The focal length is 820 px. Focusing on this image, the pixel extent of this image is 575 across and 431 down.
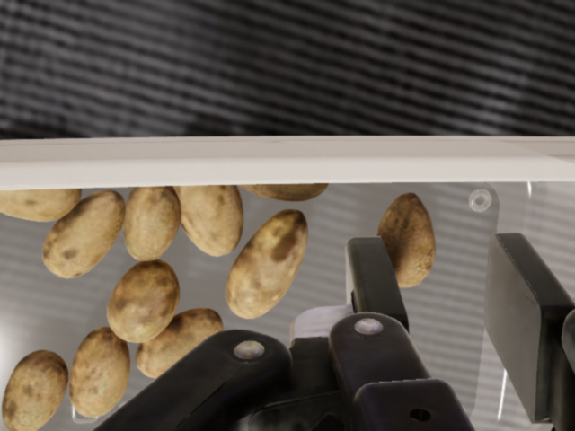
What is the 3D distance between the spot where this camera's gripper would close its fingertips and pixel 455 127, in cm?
3.3

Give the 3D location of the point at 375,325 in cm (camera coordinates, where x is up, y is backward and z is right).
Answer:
(-1.6, -12.3, 1.3)

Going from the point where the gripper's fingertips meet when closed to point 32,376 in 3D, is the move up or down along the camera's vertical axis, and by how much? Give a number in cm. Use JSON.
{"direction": "down", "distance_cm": 2.0}

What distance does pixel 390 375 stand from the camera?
0.110 m

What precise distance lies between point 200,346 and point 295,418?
0.017 meters

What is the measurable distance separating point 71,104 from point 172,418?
80 mm

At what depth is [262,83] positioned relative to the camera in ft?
0.549

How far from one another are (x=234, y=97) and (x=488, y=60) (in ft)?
0.179

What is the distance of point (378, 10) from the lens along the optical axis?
16.6 centimetres

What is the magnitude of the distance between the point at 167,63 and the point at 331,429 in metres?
0.080

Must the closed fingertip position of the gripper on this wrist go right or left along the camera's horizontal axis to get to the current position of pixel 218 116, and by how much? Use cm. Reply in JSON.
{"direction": "left", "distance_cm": 4.4}

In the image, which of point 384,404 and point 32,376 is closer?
point 384,404

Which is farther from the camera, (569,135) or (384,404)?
(569,135)

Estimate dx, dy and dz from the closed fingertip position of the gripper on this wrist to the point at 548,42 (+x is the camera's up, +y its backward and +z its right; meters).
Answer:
(0.049, -0.004, 0.026)

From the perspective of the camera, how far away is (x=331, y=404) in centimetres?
12.1

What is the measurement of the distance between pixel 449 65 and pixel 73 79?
0.077 metres

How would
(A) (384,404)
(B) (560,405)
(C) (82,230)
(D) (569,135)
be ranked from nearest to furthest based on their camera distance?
(A) (384,404) → (B) (560,405) → (C) (82,230) → (D) (569,135)

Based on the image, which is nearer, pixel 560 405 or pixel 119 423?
pixel 119 423

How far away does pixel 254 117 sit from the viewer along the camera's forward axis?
0.555ft

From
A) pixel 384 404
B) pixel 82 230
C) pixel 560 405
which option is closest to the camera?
pixel 384 404

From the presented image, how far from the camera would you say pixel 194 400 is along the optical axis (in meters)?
0.107

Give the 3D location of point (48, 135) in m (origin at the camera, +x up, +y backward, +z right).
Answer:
(0.016, -0.163, -0.047)

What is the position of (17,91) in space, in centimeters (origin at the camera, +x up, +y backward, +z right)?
(2.4, -15.9, -5.2)

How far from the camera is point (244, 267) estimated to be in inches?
6.64

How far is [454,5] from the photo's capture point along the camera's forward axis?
0.169 meters

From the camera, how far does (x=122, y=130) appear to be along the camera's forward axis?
0.165 m

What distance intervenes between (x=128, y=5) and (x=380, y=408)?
97 mm
